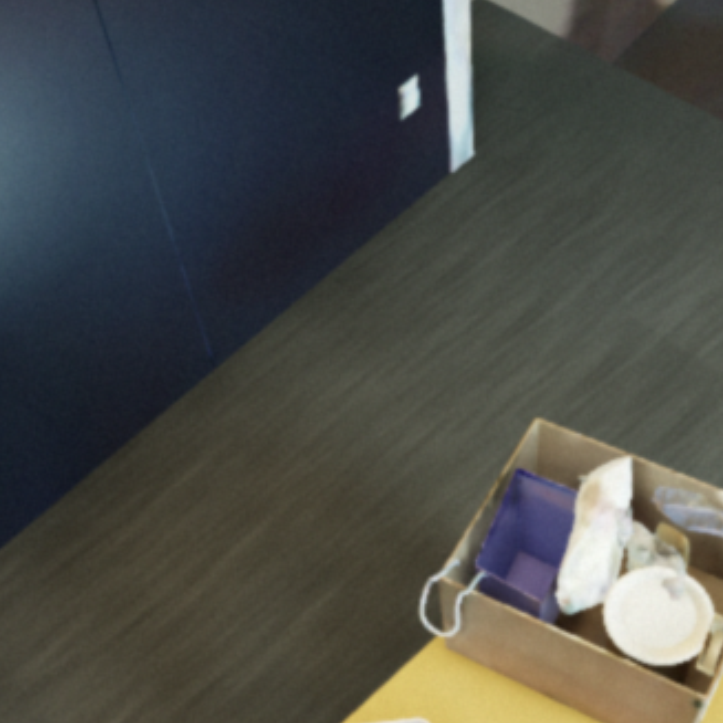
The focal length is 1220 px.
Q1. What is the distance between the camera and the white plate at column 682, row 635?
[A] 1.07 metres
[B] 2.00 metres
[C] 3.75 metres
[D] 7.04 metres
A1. [B] 2.00 metres

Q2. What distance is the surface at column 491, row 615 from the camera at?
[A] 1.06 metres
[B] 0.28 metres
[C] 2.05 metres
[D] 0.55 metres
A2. [C] 2.05 metres

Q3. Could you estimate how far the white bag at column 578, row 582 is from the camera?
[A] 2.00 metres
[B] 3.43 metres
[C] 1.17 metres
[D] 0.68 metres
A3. [A] 2.00 metres

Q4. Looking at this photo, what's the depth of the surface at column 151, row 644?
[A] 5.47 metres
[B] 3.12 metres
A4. [B] 3.12 metres

